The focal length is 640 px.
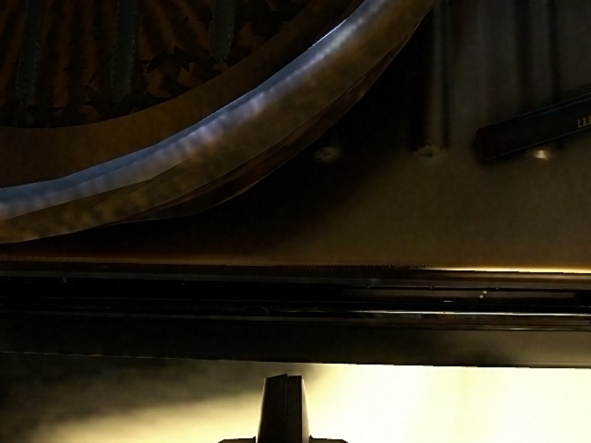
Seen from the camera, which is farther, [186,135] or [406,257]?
[406,257]

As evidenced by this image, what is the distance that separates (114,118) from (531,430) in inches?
12.85

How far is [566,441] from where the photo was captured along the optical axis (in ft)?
1.260

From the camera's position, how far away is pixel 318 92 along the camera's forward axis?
117 mm

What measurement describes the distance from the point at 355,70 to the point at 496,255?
2.67 inches

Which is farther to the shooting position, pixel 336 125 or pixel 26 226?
pixel 336 125

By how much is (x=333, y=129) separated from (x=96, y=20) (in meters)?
0.077

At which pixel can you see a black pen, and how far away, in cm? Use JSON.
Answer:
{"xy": [517, 137], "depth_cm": 16.0}

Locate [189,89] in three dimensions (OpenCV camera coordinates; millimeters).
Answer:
(-29, -37, 178)

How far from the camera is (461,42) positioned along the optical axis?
17.3cm

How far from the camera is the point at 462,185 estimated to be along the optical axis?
0.166 m

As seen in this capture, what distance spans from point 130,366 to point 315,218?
0.294 metres

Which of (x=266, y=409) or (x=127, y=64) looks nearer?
(x=266, y=409)

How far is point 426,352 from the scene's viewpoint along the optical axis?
0.526 feet

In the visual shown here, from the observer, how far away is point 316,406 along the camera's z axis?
0.404 metres

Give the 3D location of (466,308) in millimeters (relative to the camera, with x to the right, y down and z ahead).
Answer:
(91, 46, 340)

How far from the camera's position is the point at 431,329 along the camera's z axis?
161mm

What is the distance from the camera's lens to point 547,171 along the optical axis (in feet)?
0.539
